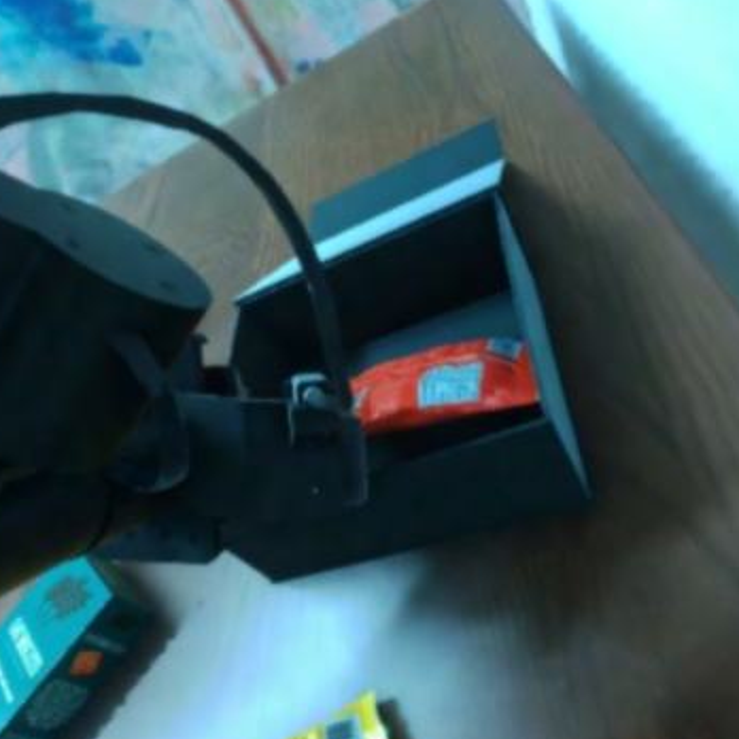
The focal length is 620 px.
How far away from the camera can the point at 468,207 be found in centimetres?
38.9

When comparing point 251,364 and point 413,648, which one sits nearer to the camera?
point 413,648

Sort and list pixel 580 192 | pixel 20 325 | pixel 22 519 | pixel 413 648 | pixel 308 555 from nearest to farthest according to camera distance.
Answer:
pixel 20 325 → pixel 22 519 → pixel 413 648 → pixel 308 555 → pixel 580 192

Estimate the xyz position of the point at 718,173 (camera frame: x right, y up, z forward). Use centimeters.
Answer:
(29.0, 16.2, 52.0)

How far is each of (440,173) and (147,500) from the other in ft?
1.441

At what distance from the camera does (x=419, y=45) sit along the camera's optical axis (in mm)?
795

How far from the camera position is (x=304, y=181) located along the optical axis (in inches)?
28.11

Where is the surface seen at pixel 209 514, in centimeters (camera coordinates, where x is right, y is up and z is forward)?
(-6.8, -6.2, 26.2)

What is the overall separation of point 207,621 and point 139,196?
0.763 metres

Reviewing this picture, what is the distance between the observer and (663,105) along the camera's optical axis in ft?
1.945

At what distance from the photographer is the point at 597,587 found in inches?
11.25

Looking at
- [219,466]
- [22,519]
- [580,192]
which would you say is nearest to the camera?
[22,519]

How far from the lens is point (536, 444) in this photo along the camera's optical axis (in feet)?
0.894

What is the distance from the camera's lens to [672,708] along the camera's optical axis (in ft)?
0.796

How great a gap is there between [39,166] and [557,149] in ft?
3.901

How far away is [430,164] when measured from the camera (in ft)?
1.961

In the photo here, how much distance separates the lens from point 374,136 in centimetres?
69.7

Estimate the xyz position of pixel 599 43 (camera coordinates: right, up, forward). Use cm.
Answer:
(26.7, 37.6, 73.4)

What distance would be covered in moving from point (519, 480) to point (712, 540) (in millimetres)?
88

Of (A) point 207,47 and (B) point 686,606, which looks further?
(A) point 207,47

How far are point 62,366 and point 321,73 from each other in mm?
863

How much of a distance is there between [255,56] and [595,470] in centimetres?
105.1

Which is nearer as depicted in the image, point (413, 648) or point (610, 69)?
point (413, 648)
